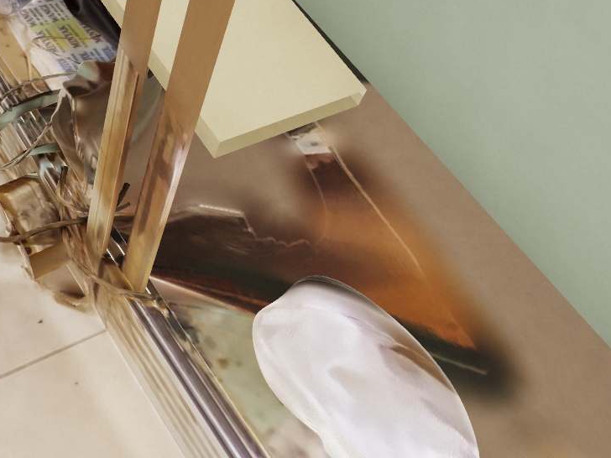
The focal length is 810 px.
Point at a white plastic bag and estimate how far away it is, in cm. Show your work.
Position in the image: (326, 340)
Edge pixels: (315, 432), (417, 341)
Size in pixels = √((417 − 315)² + (432 − 341)²) = 137 px
Real size ≈ 13.4 cm
Depth = focal length × real size / size in pixels = 810 × 13.4 / 137 = 79.2 cm
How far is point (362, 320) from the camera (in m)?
0.787
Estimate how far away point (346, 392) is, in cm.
76.1
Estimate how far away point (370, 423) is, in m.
0.754
